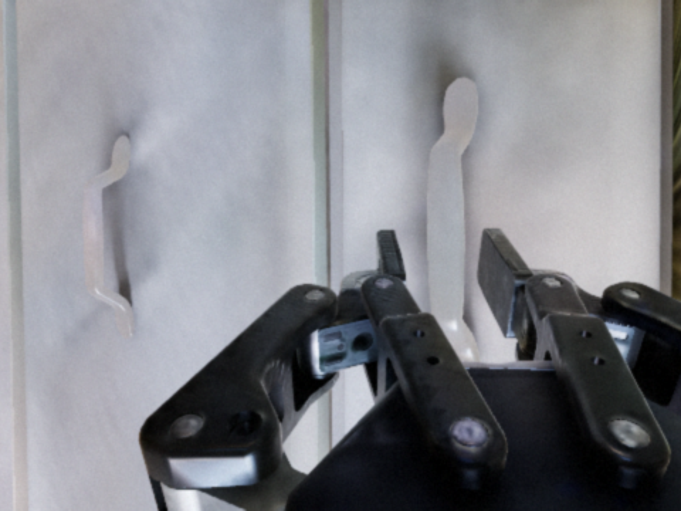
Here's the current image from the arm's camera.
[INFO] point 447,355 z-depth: 9.0 cm
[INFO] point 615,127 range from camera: 16.1 cm
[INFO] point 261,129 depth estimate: 24.7 cm
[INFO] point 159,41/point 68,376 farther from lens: point 68,376
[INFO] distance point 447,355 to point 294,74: 18.9 cm
